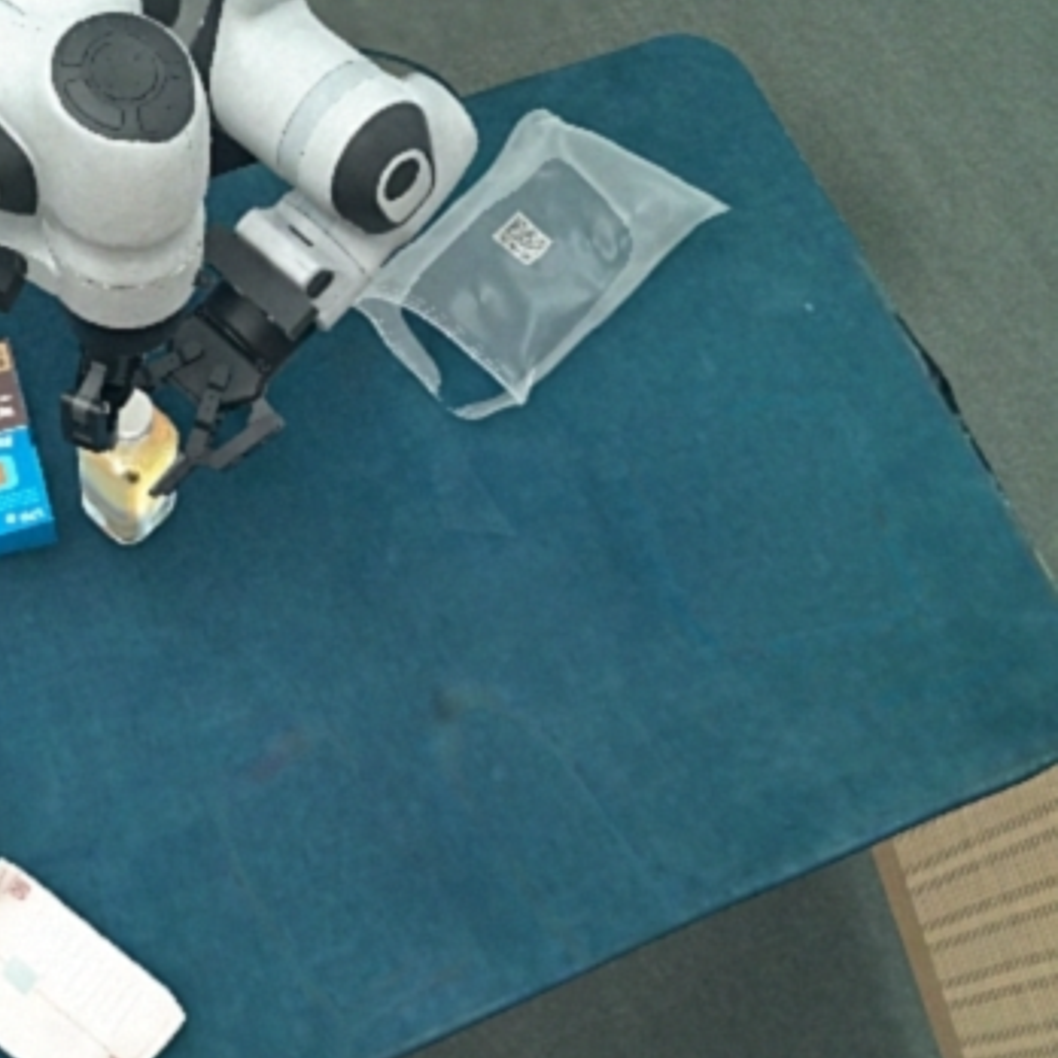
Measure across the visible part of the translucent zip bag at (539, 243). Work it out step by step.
True size ≈ 24.7 cm
Endpoints: (408, 367), (634, 155)
Apparent size = √((634 − 408)² + (367 − 155)²) = 310 px
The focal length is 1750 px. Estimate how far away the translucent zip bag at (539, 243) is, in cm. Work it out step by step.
Distance from the camera = focal length × true size ÷ apparent size = 1750 × 24.7 ÷ 310 = 139.4 cm
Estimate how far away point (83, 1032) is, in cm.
116.4
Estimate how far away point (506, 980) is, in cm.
122.3
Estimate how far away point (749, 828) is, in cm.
127.6
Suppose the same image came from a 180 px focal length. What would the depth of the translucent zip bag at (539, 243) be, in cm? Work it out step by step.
Distance from the camera = focal length × true size ÷ apparent size = 180 × 24.7 ÷ 310 = 14.3 cm
